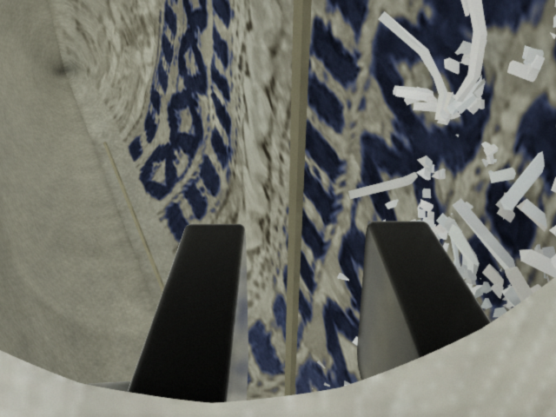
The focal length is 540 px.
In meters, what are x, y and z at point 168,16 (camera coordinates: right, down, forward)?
(-0.066, -0.117, 0.330)

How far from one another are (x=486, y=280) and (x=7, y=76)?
0.326 metres

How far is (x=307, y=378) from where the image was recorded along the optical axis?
0.789ft

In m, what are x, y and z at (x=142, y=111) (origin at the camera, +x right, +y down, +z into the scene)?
(-0.090, -0.065, 0.361)

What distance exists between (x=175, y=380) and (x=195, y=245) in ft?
0.071

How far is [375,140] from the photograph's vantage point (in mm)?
185

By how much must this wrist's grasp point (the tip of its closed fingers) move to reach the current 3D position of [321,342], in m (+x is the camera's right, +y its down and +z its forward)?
(0.015, 0.047, 0.165)

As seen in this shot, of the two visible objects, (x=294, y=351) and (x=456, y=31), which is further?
(x=456, y=31)

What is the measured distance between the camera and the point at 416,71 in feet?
0.522

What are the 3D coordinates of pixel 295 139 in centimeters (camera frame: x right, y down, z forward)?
(0.2, -0.9, 7.0)

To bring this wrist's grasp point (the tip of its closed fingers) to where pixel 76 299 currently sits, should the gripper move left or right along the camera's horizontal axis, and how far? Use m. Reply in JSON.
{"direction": "left", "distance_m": 0.105}

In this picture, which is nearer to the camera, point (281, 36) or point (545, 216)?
point (545, 216)

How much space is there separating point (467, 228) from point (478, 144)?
0.022 metres

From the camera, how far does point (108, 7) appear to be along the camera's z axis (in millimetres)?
372

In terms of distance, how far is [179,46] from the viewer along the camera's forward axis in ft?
1.072

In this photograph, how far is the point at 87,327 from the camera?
26.4 cm

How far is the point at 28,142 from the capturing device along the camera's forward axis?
13.01 inches

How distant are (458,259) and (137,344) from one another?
0.177 m

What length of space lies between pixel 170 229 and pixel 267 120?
9.9 cm

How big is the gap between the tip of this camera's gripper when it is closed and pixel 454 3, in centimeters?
10.1

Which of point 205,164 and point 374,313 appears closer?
point 374,313

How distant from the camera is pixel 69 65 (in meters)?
0.405

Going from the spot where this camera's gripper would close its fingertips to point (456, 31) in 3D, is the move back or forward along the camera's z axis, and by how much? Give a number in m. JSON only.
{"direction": "forward", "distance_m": 0.069}

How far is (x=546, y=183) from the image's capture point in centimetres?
11.4

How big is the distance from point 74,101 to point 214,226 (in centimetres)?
35.9

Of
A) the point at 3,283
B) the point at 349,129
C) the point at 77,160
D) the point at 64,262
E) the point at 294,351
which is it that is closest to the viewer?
the point at 294,351

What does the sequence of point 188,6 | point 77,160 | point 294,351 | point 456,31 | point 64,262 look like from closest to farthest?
1. point 294,351
2. point 456,31
3. point 64,262
4. point 188,6
5. point 77,160
